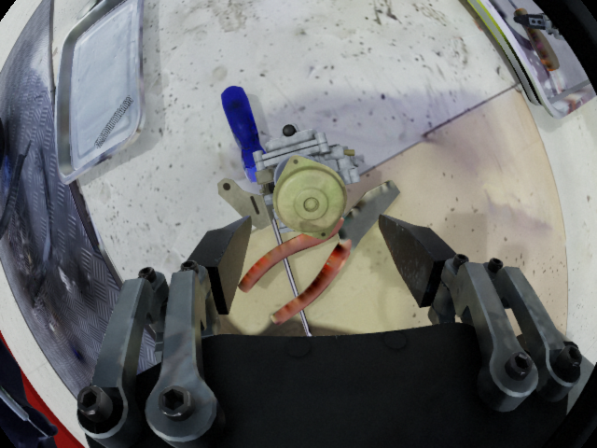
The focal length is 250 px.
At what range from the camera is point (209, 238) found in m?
0.090

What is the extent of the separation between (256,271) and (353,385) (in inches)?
8.24

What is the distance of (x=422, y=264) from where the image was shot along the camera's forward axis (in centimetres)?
8.0

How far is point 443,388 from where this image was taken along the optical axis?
0.031m

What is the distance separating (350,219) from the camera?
0.757 ft

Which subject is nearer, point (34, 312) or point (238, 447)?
point (238, 447)

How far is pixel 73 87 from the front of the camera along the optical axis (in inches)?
9.95

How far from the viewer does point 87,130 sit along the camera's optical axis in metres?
0.261

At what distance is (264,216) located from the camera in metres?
0.194

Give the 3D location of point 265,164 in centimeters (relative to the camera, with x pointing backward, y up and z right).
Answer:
(-17.4, 4.3, -2.4)

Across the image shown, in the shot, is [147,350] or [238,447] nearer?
[238,447]

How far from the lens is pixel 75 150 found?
0.884 ft

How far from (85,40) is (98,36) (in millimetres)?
46

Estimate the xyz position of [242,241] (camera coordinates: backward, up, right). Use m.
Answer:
(-0.109, -0.008, -0.025)

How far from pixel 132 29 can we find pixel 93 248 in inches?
13.39

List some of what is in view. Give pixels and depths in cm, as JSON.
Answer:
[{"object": "small metal tray", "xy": [94, 47], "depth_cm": 23.7}, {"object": "red handled pliers", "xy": [361, 209], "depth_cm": 22.9}, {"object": "round brass-colored component", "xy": [320, 196], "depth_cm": 16.0}, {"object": "blue handled screwdriver", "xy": [239, 113], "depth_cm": 21.2}]

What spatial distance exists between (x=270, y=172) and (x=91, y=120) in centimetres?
31.4
